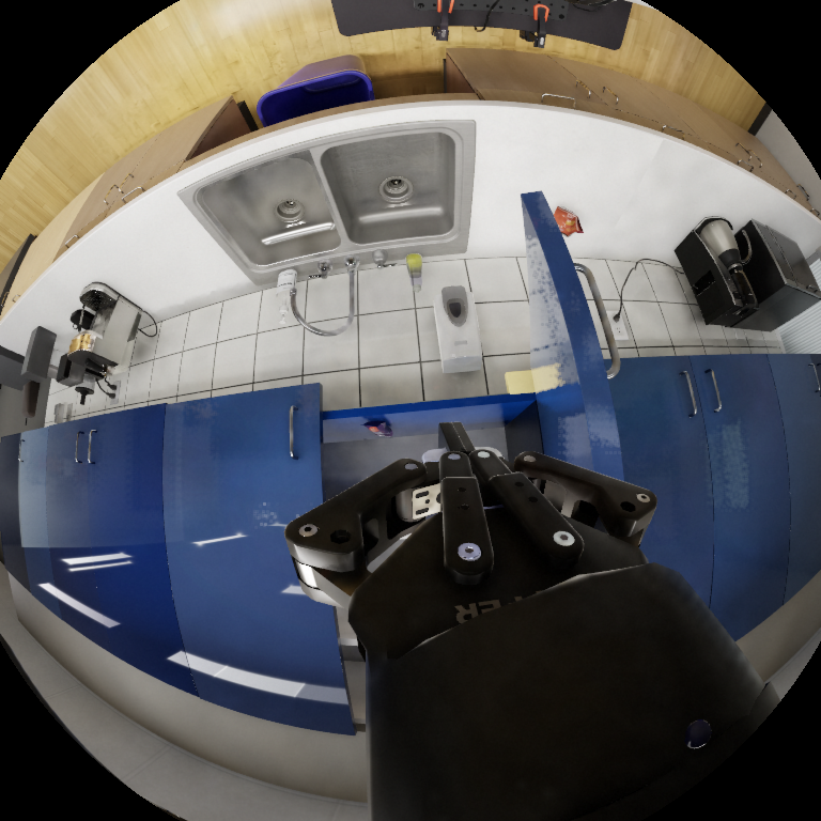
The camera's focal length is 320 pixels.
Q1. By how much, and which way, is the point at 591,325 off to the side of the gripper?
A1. Something like 9.6 centimetres right.

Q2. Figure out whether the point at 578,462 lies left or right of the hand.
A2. Right, I think.

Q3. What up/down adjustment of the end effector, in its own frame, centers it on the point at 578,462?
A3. I'd say 3.5 centimetres down.

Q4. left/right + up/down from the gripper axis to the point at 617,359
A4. Go 14.2 centimetres right and 3.8 centimetres up.

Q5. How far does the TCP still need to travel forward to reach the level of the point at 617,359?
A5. Around 4.8 centimetres forward.

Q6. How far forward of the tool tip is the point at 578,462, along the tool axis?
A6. The point at 578,462: 2.6 centimetres.

